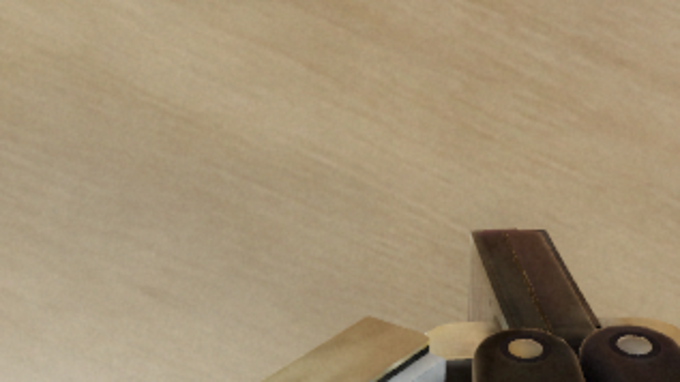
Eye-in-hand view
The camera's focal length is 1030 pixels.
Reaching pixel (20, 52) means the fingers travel 3.3 inches to the left, 1.2 inches up and 1.3 inches forward.
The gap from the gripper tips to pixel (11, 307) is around 4.0 inches.
